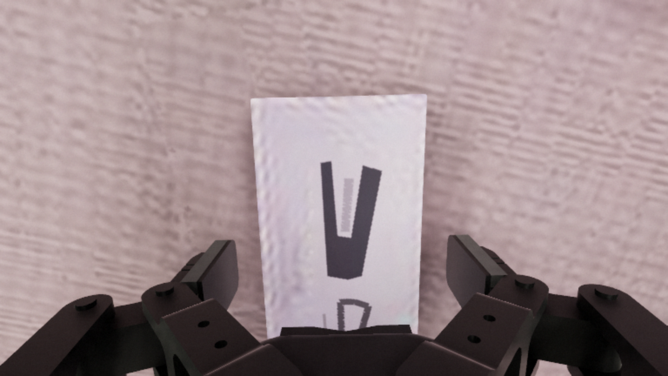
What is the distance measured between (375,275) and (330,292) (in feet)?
0.063

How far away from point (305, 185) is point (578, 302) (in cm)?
9.0

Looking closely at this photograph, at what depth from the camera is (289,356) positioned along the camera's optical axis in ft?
0.252

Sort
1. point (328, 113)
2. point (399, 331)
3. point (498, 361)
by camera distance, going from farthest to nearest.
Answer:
point (328, 113)
point (399, 331)
point (498, 361)

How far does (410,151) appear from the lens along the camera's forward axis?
132mm

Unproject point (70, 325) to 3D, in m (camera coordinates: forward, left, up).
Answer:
(0.088, 0.064, -0.033)

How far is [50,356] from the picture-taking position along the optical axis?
0.077 m

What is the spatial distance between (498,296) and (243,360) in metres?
0.067

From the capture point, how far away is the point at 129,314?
3.96 inches

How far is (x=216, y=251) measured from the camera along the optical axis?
0.131m

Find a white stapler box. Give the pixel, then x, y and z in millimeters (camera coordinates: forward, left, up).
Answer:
[335,212], at (137, 0, -9)

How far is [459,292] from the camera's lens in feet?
0.436

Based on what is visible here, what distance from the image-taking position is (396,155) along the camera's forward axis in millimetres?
132

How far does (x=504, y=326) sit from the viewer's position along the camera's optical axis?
7.5 cm

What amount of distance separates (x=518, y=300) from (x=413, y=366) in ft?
0.154

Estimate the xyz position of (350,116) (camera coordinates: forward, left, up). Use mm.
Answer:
(129, -6, 25)

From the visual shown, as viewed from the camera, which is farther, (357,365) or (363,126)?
(363,126)

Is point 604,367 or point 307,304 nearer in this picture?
point 604,367
